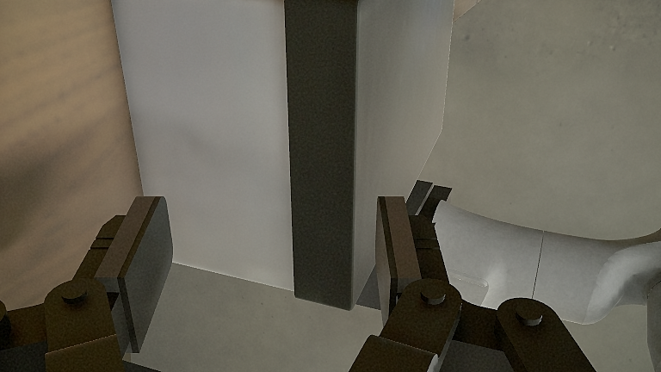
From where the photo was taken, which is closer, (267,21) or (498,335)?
(498,335)

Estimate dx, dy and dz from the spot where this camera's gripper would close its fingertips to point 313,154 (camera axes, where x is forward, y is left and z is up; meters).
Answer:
(0.031, -0.010, 0.022)

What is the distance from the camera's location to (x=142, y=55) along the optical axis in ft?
0.70

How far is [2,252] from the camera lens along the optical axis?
0.18 meters

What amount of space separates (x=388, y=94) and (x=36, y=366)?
0.470ft

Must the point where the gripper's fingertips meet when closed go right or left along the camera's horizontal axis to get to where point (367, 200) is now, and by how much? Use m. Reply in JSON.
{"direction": "right", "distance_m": 0.029}

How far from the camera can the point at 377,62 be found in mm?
207

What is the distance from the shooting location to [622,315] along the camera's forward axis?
1379 millimetres

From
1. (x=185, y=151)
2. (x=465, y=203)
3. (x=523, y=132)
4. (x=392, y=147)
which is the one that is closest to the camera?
(x=185, y=151)

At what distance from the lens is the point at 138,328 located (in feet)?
0.49

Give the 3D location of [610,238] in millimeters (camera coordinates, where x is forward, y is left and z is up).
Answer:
(1330, -570, -108)

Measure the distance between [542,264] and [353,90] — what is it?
2.257ft

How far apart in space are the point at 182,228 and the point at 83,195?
0.04 metres

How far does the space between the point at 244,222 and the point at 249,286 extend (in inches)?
58.03

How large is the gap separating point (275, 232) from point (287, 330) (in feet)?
4.92

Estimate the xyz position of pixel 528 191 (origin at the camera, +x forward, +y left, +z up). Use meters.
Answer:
(1.351, -0.410, -0.012)

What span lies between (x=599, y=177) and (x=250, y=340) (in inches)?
38.02

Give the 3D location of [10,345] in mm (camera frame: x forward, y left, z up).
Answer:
(128, 63, -31)

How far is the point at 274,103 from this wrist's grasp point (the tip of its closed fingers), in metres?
0.05

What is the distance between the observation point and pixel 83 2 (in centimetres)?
19.6

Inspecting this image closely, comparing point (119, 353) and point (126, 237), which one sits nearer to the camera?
point (119, 353)

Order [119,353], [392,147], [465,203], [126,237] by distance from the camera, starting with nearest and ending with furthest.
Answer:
[119,353], [126,237], [392,147], [465,203]

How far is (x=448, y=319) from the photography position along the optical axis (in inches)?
5.01

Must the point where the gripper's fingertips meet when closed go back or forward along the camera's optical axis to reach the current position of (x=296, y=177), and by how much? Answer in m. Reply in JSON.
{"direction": "forward", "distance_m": 0.038}

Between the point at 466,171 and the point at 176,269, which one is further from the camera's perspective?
the point at 176,269

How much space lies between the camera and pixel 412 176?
30.2 cm

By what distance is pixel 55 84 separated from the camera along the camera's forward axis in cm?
19.1
